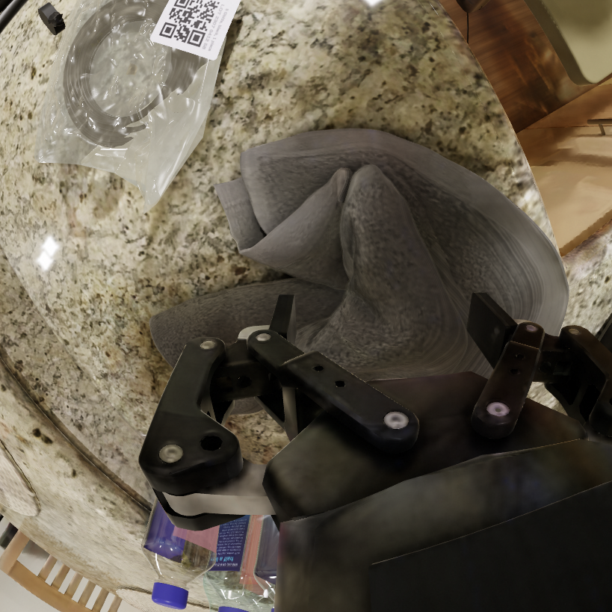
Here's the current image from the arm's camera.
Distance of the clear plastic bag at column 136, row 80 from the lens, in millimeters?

184 mm.

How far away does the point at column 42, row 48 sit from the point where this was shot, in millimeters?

180 mm.

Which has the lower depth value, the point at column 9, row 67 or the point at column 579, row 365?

The point at column 579, row 365.

